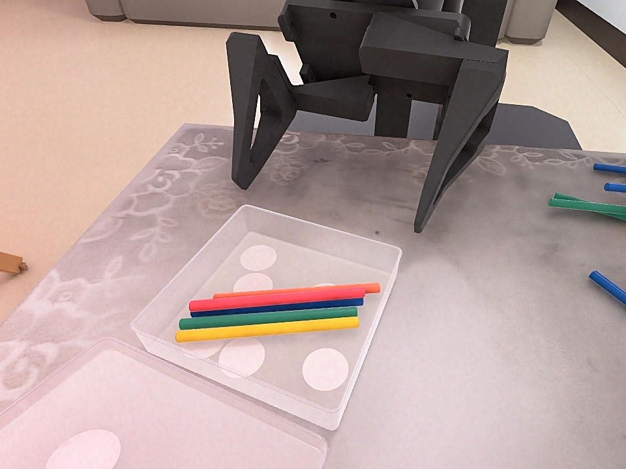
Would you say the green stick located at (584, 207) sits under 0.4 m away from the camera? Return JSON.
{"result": true}
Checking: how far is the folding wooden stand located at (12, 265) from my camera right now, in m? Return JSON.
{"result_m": 0.833}
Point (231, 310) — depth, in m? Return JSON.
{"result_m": 0.173}
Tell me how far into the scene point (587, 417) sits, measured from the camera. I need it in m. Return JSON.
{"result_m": 0.136}
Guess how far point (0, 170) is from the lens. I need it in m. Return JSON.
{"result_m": 1.143}
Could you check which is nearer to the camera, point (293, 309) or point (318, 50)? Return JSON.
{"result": "point (293, 309)"}
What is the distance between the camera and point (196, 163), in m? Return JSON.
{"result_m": 0.274}
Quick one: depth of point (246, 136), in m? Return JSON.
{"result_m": 0.217}
